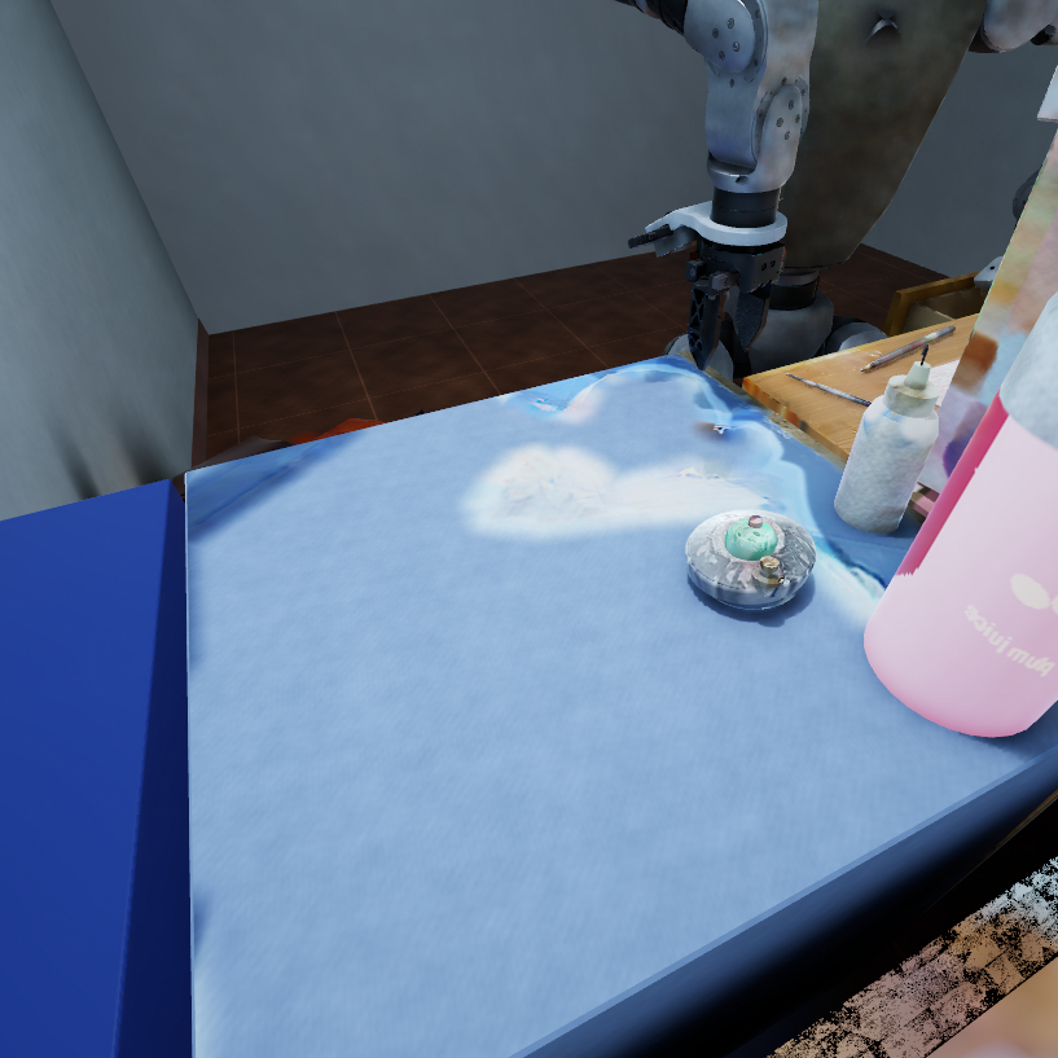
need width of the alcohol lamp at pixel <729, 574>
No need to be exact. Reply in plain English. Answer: 7 cm, roughly.
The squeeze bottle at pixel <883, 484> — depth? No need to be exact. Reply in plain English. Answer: 38 cm, roughly.
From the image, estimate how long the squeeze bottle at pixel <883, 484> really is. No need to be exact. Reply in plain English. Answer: I'd say 12 cm.
